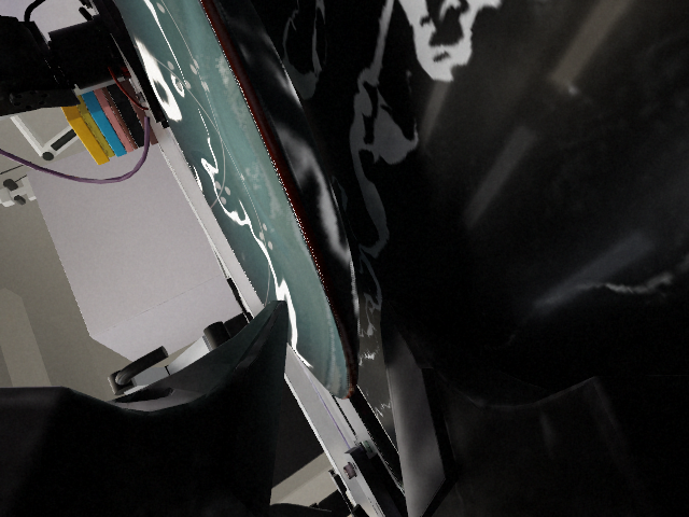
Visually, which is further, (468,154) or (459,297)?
(459,297)

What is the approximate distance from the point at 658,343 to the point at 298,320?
0.18 meters

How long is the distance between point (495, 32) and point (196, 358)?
1.06 metres

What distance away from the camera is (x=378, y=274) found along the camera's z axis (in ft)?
0.48

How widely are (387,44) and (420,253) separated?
2.02 inches

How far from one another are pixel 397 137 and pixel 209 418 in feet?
0.23

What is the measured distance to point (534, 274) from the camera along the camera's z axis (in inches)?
3.02

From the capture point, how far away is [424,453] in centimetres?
8.9

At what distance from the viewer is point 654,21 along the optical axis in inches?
1.71

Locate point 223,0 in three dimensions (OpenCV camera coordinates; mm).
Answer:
(-22, -47, 78)

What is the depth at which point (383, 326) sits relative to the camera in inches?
5.56

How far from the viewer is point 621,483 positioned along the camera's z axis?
0.103 ft

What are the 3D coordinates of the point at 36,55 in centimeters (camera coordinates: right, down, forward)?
(-32.0, -21.0, 43.8)

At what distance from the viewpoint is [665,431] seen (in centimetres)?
3.2

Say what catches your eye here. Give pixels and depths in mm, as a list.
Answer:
- book [73,112]: 827 mm
- teal plate [283,257]: 227 mm

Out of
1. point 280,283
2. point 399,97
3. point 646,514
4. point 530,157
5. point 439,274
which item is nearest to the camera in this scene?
point 646,514

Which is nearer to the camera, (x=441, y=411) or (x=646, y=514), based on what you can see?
(x=646, y=514)

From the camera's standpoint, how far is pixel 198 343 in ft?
3.32
